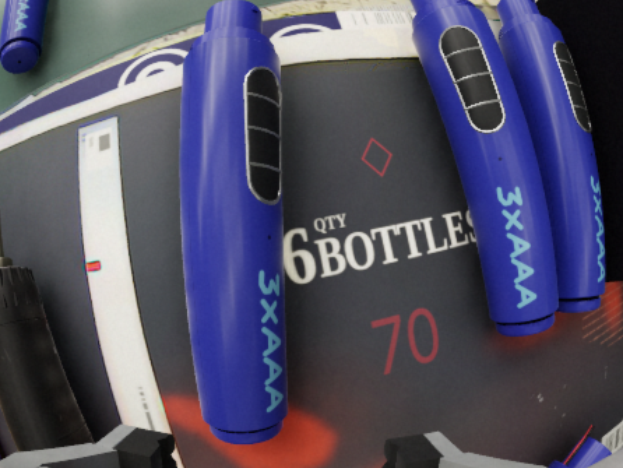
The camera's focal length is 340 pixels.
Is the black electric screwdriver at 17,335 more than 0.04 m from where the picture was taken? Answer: yes
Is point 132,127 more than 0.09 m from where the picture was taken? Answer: yes
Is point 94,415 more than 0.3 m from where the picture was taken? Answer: no
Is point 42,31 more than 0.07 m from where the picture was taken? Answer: yes
